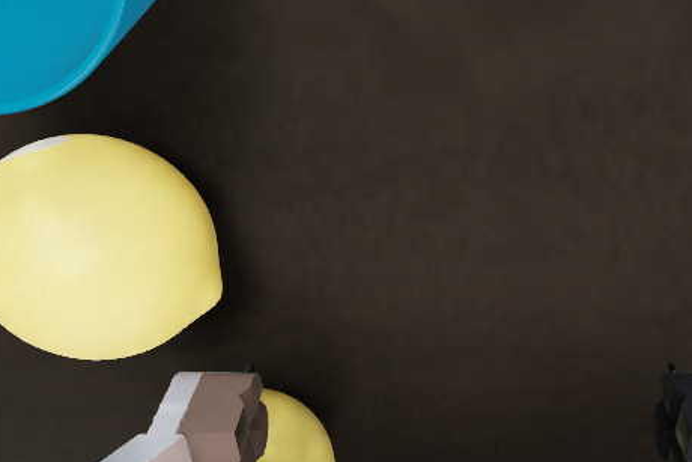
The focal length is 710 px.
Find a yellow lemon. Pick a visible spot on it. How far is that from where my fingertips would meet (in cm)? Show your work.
Where the fingertips would meet: pixel (461, 396), depth ~ 13.7 cm
Yellow lemon: pixel (118, 243), depth ~ 19.1 cm
Forward = object depth - fingertip depth = 19.1 - 13.7 = 5.4 cm
Right of the fingertips ~ -9.1 cm
Down from the fingertips ~ -3.1 cm
Total distance = sqrt(forward**2 + right**2 + down**2) = sqrt(5.4**2 + (-9.1)**2 + (-3.1)**2) = 11.0 cm
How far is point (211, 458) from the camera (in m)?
0.120
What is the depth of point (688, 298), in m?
0.264
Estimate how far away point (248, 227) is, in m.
0.253
